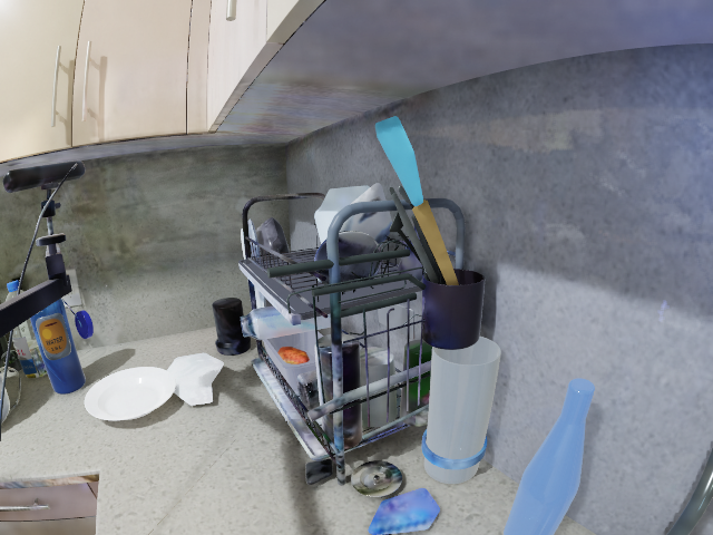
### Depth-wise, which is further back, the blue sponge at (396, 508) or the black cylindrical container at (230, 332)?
the black cylindrical container

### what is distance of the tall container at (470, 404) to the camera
41.7 centimeters

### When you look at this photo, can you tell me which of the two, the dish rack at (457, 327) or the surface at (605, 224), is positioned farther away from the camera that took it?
the dish rack at (457, 327)

